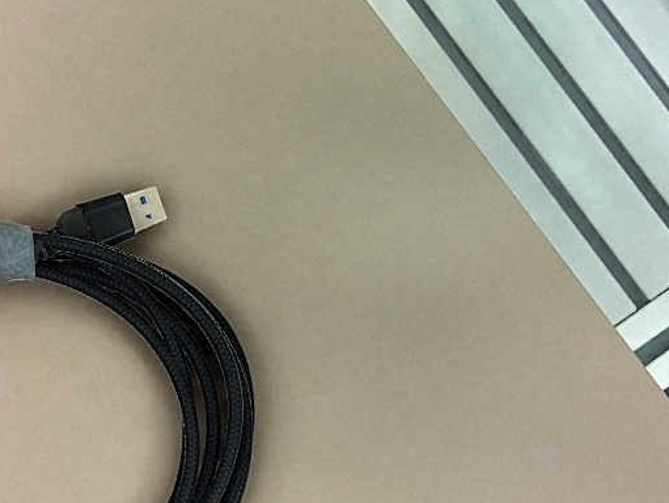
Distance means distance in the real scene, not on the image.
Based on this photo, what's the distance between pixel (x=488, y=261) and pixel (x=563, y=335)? approx. 34 millimetres
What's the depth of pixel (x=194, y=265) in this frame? approx. 814 millimetres
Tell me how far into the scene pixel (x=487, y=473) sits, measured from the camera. approx. 810 millimetres
